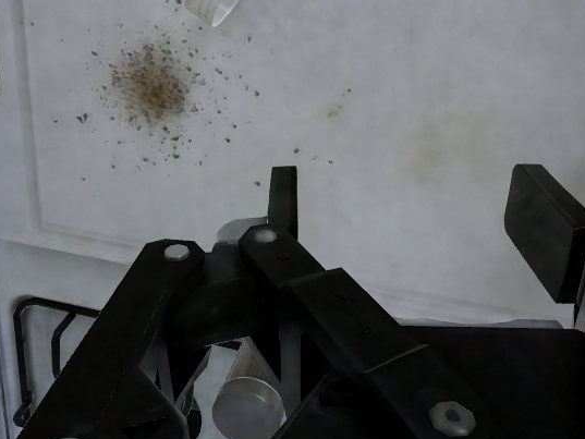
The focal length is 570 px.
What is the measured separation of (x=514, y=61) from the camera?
0.29 m

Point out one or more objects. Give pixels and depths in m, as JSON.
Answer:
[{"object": "burner grate", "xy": [56, 369], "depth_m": 0.467}]

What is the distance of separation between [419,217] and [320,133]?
0.252ft

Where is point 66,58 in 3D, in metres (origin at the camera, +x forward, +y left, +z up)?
(0.338, 0.138, 0.099)

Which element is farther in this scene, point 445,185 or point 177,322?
point 445,185

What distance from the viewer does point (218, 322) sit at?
4.63 inches

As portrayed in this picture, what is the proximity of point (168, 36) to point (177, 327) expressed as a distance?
9.69 inches

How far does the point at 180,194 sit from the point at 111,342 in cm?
27.7

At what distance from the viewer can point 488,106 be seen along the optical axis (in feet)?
0.99

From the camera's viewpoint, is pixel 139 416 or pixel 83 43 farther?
pixel 83 43

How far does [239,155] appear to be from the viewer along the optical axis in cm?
34.3

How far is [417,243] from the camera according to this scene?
0.34 metres

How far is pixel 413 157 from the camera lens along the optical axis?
0.32m

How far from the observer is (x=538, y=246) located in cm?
14.9

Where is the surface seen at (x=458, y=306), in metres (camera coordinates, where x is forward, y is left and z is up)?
(0.358, -0.102, -0.053)

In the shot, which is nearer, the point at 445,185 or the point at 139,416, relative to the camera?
the point at 139,416

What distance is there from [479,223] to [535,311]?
0.217 feet

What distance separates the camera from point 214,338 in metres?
0.12
